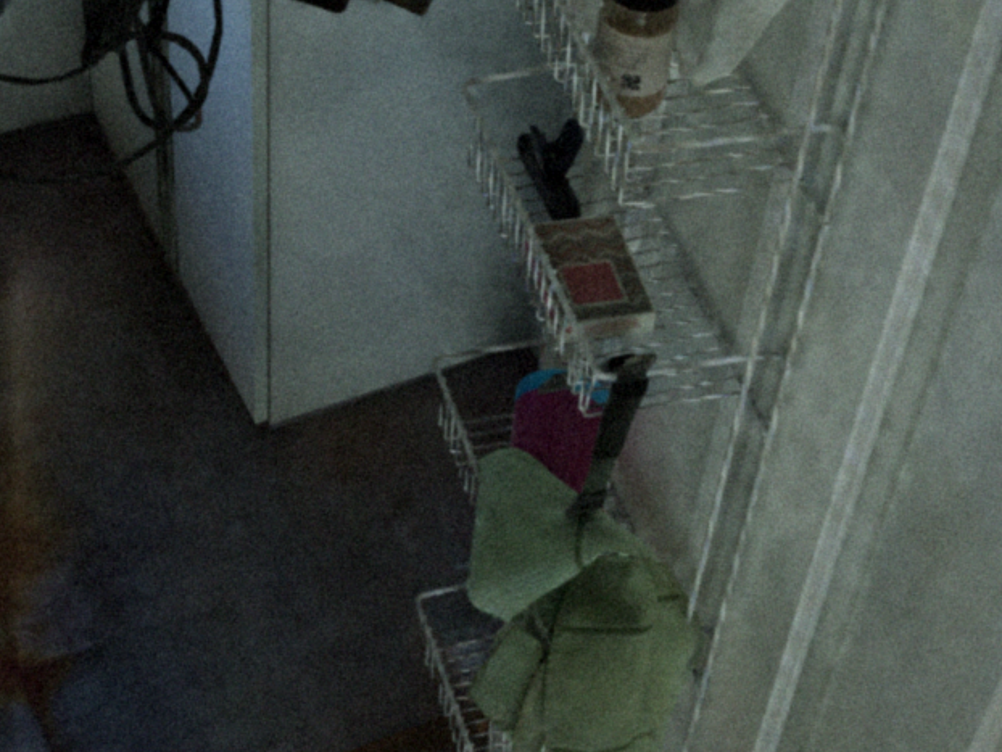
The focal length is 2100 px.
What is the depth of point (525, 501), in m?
1.540
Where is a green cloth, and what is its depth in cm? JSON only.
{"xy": [603, 683], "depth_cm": 145.5}
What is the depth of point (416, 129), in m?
2.419
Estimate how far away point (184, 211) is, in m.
2.694
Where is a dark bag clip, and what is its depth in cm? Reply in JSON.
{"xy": [545, 174], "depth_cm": 144.3}
